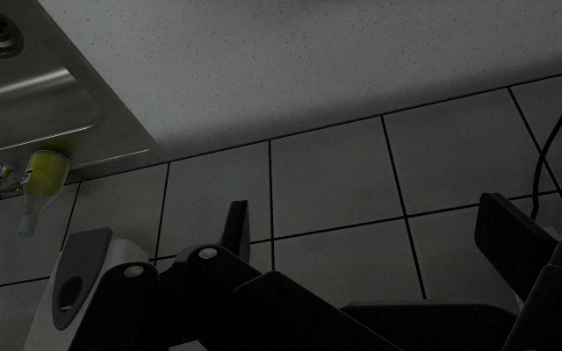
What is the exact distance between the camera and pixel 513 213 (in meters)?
0.136

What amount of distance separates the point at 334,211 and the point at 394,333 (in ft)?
1.851

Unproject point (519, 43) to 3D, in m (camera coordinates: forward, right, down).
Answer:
(0.619, 0.347, -0.192)

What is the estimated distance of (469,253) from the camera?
21.94 inches

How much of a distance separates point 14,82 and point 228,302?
0.885m

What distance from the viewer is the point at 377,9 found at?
56.4cm

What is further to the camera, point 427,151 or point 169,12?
point 427,151

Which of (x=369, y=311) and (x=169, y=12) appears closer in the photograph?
(x=369, y=311)

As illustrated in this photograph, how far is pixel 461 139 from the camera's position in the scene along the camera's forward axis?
2.144 feet

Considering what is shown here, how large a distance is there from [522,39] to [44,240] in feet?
2.845

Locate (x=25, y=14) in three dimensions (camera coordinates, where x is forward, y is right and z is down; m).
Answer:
(0.548, -0.329, -0.208)

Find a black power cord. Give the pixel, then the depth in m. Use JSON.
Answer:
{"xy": [535, 204], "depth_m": 0.499}

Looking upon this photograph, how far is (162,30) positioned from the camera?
57.7 centimetres

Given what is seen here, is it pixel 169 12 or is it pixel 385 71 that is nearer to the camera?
pixel 169 12

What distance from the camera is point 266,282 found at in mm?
94

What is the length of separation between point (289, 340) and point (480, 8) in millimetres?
610

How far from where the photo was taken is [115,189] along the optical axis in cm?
81.1

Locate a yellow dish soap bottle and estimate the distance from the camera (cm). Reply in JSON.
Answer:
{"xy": [50, 183], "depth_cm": 73.9}

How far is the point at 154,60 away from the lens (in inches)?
24.32
